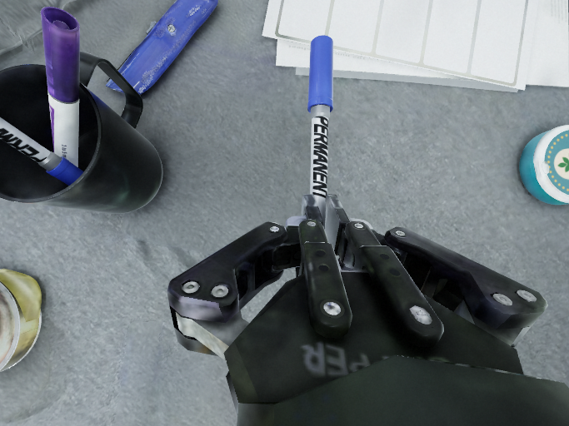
Which is nearer to the fingers' tips: the blue box cutter near (158,48) or the purple marker near (61,115)?
the purple marker
To point my fingers straight at the olive ribbon spool near (27,302), up or down in my image?
down
how far is the olive ribbon spool near (27,302) off the gripper centerline, left or right?
25.4 cm to the left
